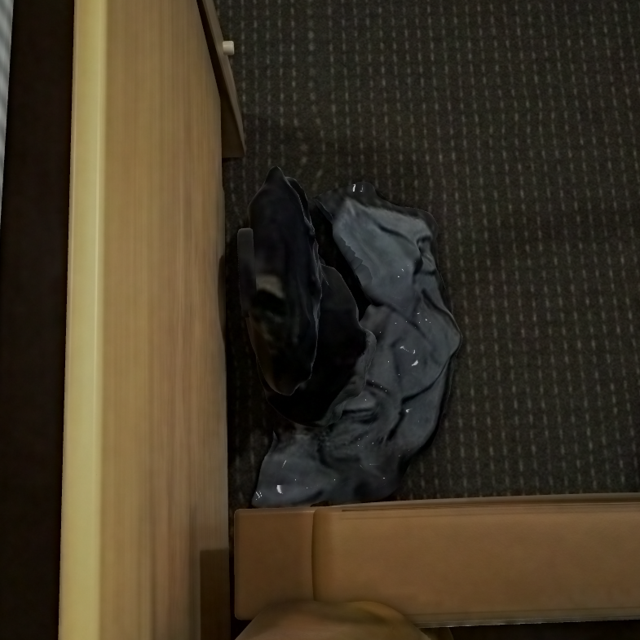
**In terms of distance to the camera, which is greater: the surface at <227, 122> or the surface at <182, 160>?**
Looks like the surface at <227, 122>.

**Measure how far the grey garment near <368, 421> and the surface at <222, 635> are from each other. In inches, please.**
Straight line: 18.8 inches.

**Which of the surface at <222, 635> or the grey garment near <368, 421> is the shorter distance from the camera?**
The surface at <222, 635> is nearer the lens.

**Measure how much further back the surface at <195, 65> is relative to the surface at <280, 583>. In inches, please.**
It's 10.9 inches deeper.

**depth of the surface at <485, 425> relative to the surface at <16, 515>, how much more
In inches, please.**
It's 29.3 inches farther away.

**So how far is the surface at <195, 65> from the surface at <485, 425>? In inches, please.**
~31.6 inches

